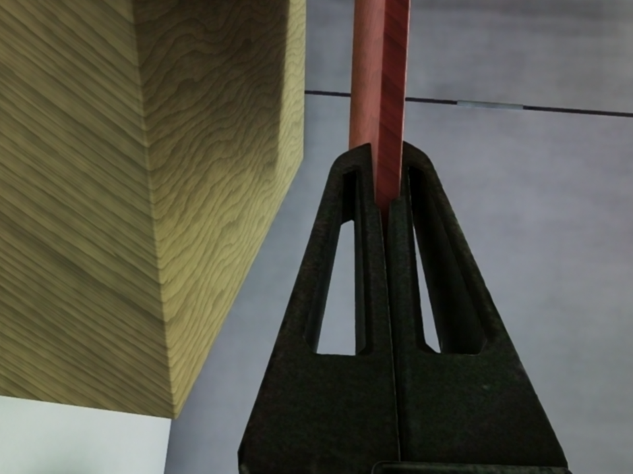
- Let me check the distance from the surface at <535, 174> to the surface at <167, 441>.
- Around 0.314 m.
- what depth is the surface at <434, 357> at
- About 0.076 m from the camera.
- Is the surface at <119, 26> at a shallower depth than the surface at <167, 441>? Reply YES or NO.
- YES
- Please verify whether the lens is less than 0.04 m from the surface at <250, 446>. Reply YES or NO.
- NO
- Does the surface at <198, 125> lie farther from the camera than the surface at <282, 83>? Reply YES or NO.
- NO
